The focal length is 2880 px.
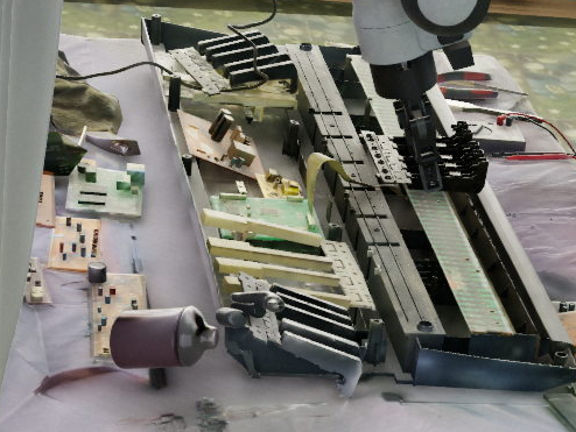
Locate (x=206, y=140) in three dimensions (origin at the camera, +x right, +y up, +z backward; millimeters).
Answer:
(-99, 92, -3505)

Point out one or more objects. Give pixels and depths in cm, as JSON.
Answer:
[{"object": "green circuit board", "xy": [126, 188], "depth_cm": 337.7}, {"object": "purplish-brown cylinder", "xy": [160, 341], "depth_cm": 290.0}, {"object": "black parallel slats", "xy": [314, 341], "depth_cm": 293.3}]

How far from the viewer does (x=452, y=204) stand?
3.400 m

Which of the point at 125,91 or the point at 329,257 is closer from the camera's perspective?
the point at 329,257

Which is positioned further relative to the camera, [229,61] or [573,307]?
[229,61]

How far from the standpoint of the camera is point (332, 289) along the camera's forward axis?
319.7cm

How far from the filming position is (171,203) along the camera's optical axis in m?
3.382

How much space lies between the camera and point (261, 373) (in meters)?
2.983

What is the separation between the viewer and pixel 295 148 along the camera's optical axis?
11.640 feet

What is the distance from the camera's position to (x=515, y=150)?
144.22 inches

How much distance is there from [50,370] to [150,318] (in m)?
0.120

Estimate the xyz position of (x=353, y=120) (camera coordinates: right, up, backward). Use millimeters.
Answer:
(84, 121, -3648)

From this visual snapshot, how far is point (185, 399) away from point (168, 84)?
0.820 metres

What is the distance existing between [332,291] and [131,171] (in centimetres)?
34.1

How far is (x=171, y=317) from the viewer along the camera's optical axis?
2908mm

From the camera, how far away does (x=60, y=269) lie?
10.389ft

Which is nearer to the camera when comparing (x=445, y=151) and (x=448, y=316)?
(x=448, y=316)

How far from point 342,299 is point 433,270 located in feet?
0.565
